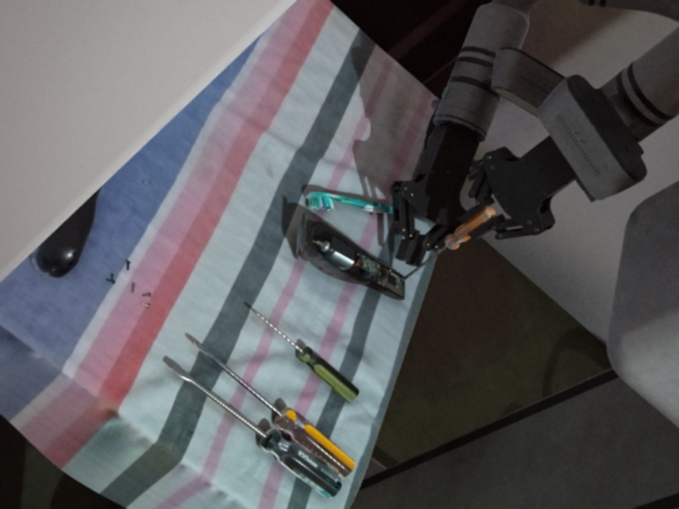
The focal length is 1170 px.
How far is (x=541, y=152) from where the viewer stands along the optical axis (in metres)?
1.028

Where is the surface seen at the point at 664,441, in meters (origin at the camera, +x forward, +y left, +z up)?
(1.096, -0.305, -0.176)

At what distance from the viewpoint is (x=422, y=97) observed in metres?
1.365

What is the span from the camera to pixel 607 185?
904mm

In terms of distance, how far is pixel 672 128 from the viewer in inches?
84.22

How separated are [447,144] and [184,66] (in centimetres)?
64.4

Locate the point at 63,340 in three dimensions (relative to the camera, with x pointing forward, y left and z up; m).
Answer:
(0.925, 0.219, -0.068)

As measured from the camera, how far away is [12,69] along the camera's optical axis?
0.588 m

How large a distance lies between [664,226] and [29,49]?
1.929 feet

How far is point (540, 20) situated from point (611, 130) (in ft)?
3.970

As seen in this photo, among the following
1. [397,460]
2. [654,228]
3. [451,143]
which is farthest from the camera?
[397,460]

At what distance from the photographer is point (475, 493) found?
4.242 feet

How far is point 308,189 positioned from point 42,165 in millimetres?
561

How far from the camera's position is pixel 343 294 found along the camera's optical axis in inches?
45.05

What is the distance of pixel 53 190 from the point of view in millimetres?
643

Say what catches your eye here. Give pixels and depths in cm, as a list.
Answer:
- orange screwdriver (472, 225): 109.9 cm
- large screwdriver (314, 443): 101.5 cm
- flat head screwdriver (315, 469): 100.1 cm
- teal toothbrush (317, 203): 115.8 cm
- black hair clipper (329, 255): 112.0 cm

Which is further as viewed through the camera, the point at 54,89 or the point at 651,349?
the point at 651,349

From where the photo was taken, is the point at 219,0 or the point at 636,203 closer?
the point at 219,0
